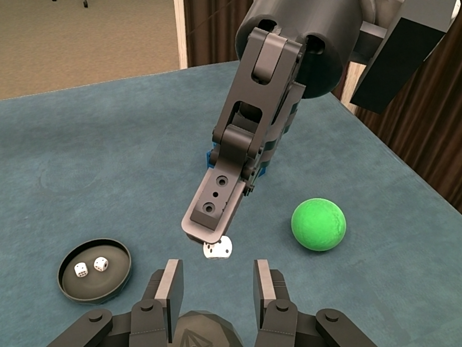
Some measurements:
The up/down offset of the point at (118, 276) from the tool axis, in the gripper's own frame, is 5 inches down.
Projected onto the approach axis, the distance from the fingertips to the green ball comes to 9 inches.
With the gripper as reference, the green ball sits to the right.
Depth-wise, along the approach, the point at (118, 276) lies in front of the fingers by 8 inches.
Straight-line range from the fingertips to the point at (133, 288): 11 inches.
